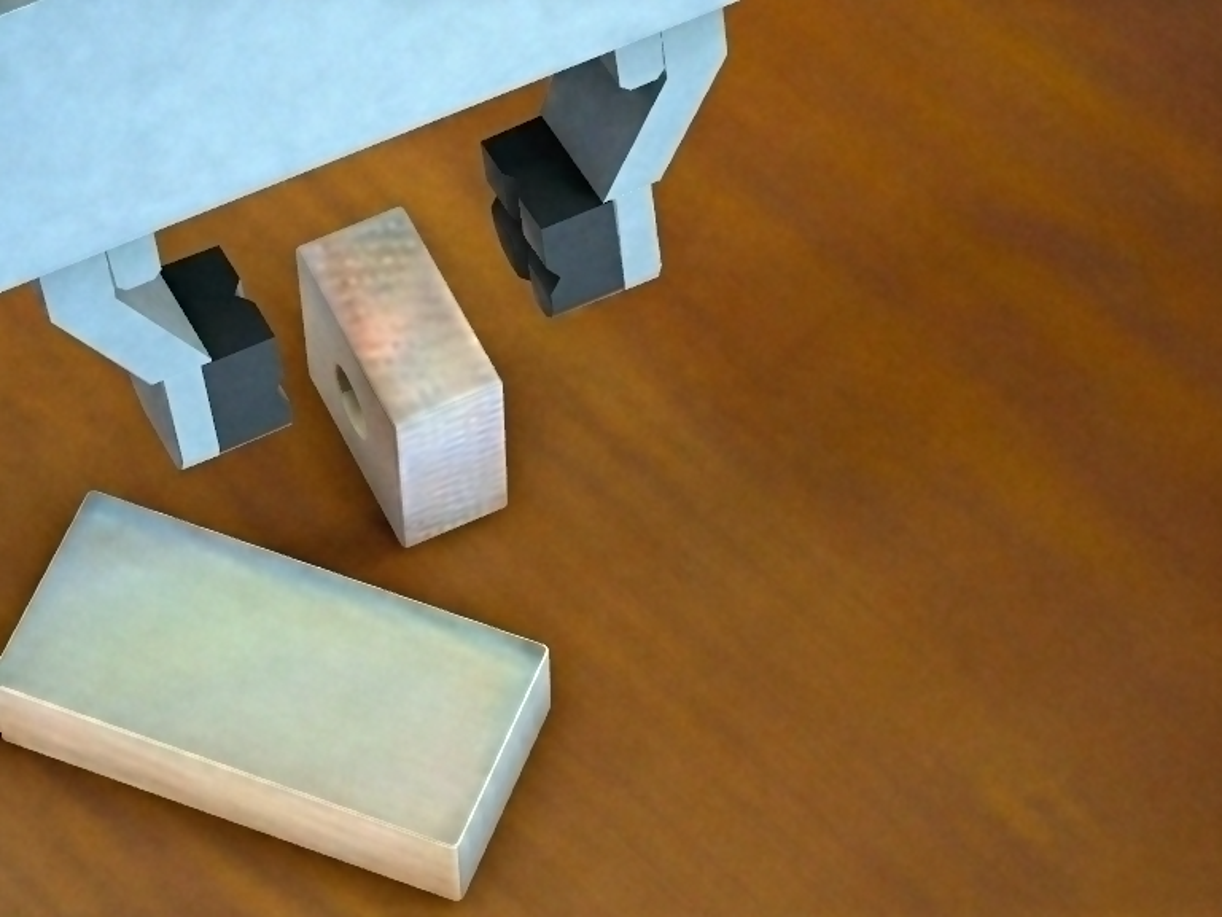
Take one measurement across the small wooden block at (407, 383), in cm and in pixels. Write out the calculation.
Real size ≈ 4.0 cm
Edge pixels: (327, 234), (480, 517)
Size in the image = √((480 - 327)² + (517 - 234)²) = 322 px
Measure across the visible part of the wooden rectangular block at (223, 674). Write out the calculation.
Real size ≈ 6.2 cm
Edge pixels: (28, 605), (516, 779)
Size in the image = √((516 - 28)² + (779 - 605)²) = 518 px
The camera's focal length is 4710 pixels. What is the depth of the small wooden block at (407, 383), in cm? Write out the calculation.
Depth = focal length · real size / size in the image = 4710 · 4.0 / 322 = 58.5 cm
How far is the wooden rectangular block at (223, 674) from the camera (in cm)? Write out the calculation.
Depth = focal length · real size / size in the image = 4710 · 6.2 / 518 = 56.4 cm
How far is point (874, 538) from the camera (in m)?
0.59
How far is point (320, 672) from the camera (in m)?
0.56
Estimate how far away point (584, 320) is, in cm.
60.3
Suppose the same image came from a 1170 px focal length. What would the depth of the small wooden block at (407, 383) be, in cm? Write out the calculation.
Depth = focal length · real size / size in the image = 1170 · 4.0 / 322 = 14.5 cm
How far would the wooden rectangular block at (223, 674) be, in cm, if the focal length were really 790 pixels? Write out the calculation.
Depth = focal length · real size / size in the image = 790 · 6.2 / 518 = 9.5 cm
